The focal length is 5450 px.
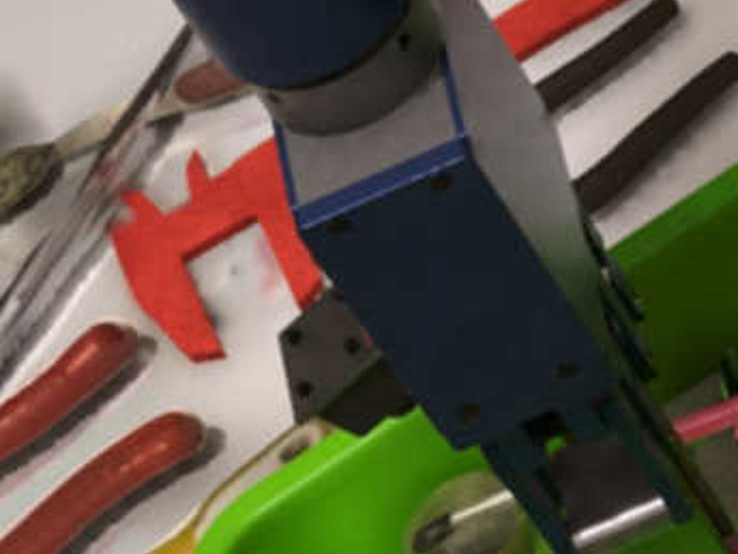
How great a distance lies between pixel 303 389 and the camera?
1.190 m

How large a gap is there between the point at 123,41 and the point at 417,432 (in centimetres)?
23.2

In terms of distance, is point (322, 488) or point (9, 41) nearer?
point (322, 488)

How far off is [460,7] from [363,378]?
0.087 metres

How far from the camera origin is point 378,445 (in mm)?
1334

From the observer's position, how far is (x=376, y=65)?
1.109 m

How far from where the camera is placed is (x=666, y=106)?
1.408 metres

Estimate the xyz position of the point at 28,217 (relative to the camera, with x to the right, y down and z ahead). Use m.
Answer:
(-0.093, -0.016, 1.500)

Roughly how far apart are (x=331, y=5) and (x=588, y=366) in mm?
109

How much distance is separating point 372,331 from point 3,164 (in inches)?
15.00

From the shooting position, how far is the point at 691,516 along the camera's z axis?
1.200 meters

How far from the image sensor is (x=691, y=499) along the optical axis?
3.957 ft

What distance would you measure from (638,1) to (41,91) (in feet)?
0.599

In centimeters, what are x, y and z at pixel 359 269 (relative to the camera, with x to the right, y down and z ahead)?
(-0.2, -0.2, 112.0)

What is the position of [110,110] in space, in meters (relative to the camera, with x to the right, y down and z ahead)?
(-0.071, -0.046, 1.499)

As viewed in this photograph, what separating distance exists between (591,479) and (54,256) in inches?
11.43

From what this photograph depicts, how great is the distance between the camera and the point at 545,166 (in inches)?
46.34

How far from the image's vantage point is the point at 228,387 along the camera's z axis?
1429 mm

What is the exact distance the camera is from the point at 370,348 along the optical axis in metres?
1.180
